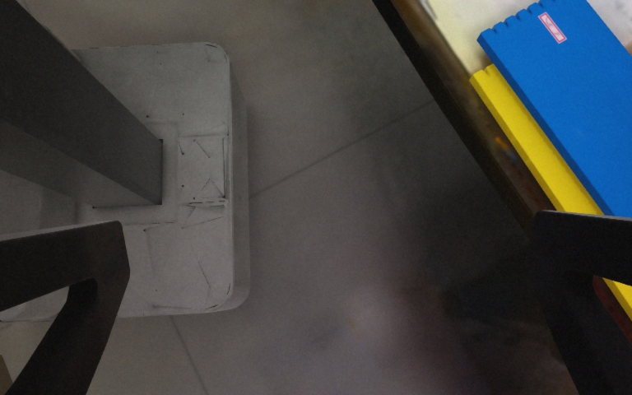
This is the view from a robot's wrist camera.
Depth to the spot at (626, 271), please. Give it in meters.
0.070

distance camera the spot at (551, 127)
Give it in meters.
0.288

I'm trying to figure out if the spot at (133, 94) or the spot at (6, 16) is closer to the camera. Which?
spot at (6, 16)

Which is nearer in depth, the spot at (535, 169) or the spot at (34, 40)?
spot at (535, 169)

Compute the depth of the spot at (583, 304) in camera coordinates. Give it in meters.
0.084

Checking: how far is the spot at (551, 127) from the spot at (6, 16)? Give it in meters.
0.459

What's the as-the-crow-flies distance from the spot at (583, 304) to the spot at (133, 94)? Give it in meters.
0.880

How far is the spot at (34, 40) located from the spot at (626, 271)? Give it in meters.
0.528

